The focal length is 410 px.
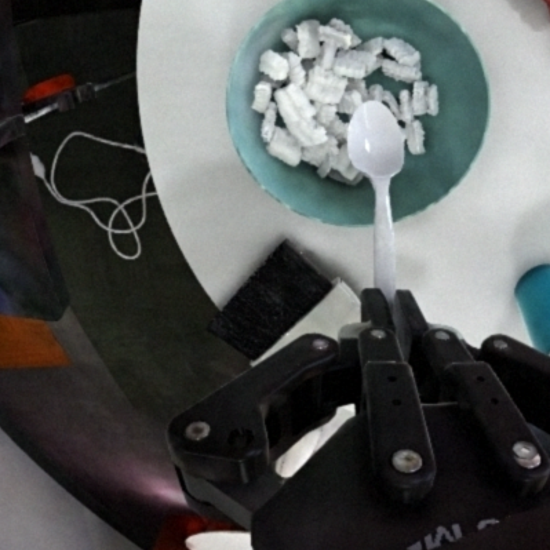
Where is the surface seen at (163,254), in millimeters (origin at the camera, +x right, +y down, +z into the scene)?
(-365, -69, 1322)

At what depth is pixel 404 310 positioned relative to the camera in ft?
0.47

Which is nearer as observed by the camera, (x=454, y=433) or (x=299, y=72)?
(x=454, y=433)

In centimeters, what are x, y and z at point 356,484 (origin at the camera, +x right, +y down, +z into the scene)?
(1.5, 4.1, 7.2)

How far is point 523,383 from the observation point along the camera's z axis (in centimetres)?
11.2

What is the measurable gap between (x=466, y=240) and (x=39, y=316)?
16.55 inches

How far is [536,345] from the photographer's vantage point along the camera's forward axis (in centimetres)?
31.7

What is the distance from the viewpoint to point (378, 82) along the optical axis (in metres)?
0.29

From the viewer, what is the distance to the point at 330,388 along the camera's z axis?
4.62 inches

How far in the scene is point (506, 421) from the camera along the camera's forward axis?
76 mm

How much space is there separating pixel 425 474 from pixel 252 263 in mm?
344

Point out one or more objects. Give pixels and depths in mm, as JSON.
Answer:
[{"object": "white spoon", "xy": [371, 120], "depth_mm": 210}]

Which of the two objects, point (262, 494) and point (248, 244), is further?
point (248, 244)

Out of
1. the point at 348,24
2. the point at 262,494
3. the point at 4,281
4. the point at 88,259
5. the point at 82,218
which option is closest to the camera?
the point at 262,494

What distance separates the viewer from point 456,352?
0.11 m

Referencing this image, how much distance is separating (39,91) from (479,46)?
1.307ft

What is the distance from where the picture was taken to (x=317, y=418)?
120mm

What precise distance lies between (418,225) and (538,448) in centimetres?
31.2
